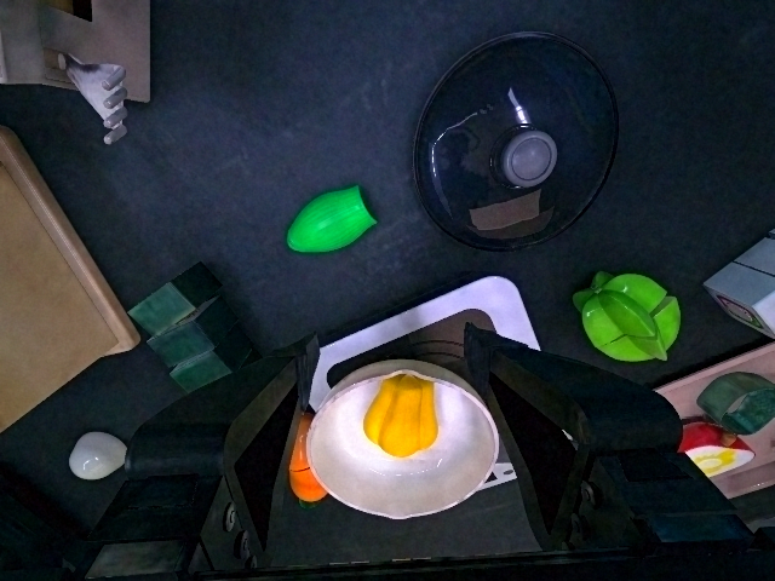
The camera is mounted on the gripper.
Q: Camera view: the dark green block at (171, 343) left or right of the gripper?
A) right
B) left
A: B
Q: Quick one: gripper-relative move to the black round lid, all three components?
A) left: 5.6cm, down: 7.0cm, forward: 7.8cm
B) right: 5.6cm, down: 7.0cm, forward: 7.8cm
C) right: 5.6cm, up: 7.0cm, forward: 7.8cm
D) left: 5.6cm, up: 7.0cm, forward: 7.8cm
A: C
Q: How far forward, along the gripper's axis, is the green toy food at (619, 299) from the tips of the jaws?
A) 36.6cm
B) 4.3cm
C) 8.8cm
D) 18.0cm
A: B
Q: In the end effector's frame, what displacement reaches the white egg?
A) left: 23.1cm, down: 16.6cm, forward: 5.7cm
B) left: 23.1cm, up: 16.6cm, forward: 5.7cm
C) right: 23.1cm, down: 16.6cm, forward: 5.7cm
D) right: 23.1cm, up: 16.6cm, forward: 5.7cm
A: A
Q: In order to align with the green toy food at (619, 299), should the arm translate left or right?
A) left
B) right
A: B
Q: Please report the distance between the fingertips and the spot at (518, 272).
A) 20.0cm
B) 7.7cm
C) 12.4cm
A: C
Q: Is the spot at (764, 367) at a distance of less than 54cm from the tips of the gripper fingers?
A) No
B) Yes
A: B
